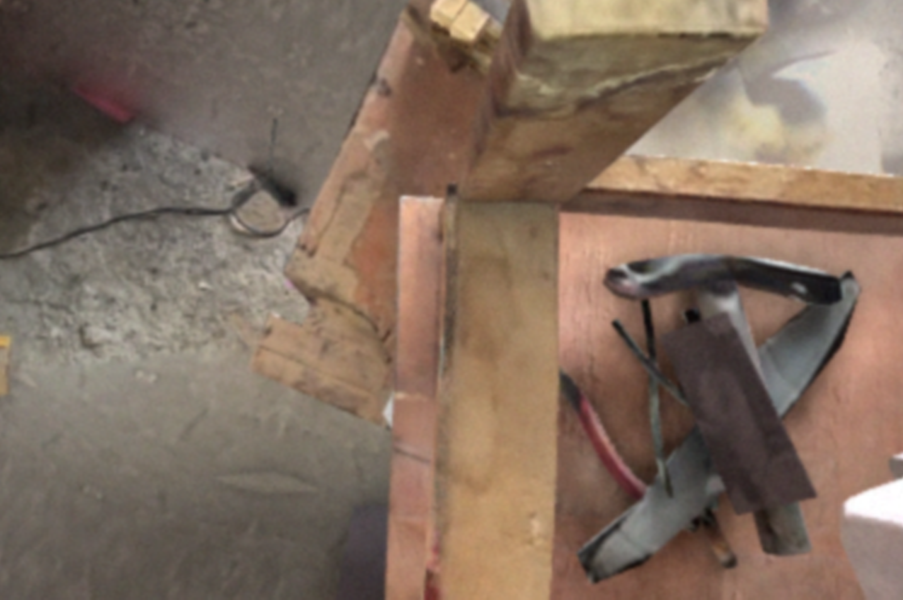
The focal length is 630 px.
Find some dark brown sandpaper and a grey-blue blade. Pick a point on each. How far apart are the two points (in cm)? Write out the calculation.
Dark brown sandpaper: pixel (768, 451), depth ~ 31.4 cm
Grey-blue blade: pixel (698, 482), depth ~ 33.9 cm
Difference across the image ~ 3.4 cm
Depth difference = 33.9 - 31.4 = 2.5 cm
Total distance = sqrt(difference across the image**2 + depth difference**2) = sqrt(3.4**2 + 2.5**2) = 4.2 cm
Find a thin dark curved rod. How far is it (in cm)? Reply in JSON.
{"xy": [657, 436], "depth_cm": 33.8}
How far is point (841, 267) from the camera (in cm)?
37.4
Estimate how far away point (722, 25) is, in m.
0.127
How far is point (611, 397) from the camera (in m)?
0.363
